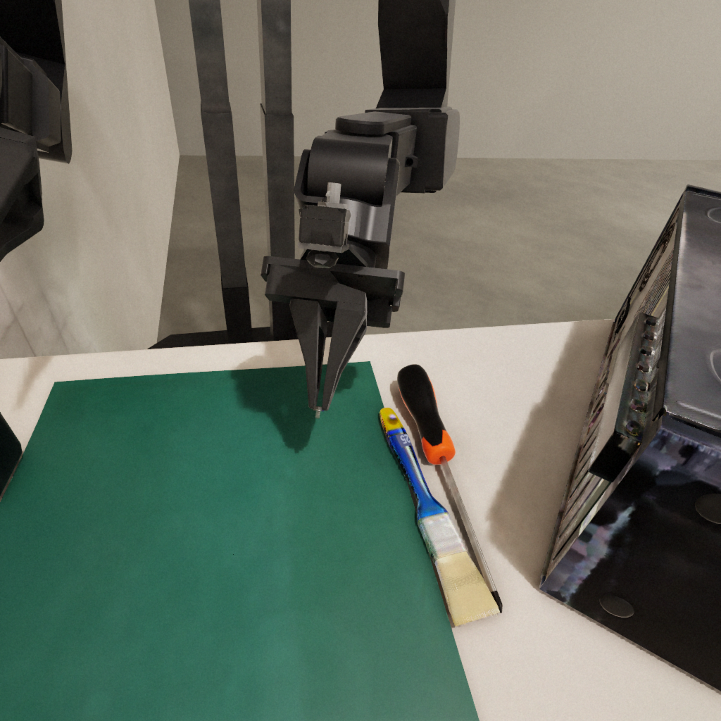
From the camera's viewpoint, is pixel (280,538) closer in than pixel (222,450)? Answer: Yes.
From the camera's viewpoint, is the blue handled paint brush @ (465,589) closer in than pixel (6,91)? Answer: Yes.
From the camera's viewpoint, is pixel (619,379) closer in than pixel (398,36)? Answer: Yes.
From the camera's viewpoint, is pixel (380,688) closer in than pixel (251,442)? Answer: Yes.
What's the spatial distance between pixel (398,36) and the blue handled paint brush @ (465,589) (centimetres)? Answer: They're about 61.0 cm apart.
Can you estimate how far pixel (619,379) is from pixel (222,450) (centimetres)? Answer: Roughly 30.4 cm.
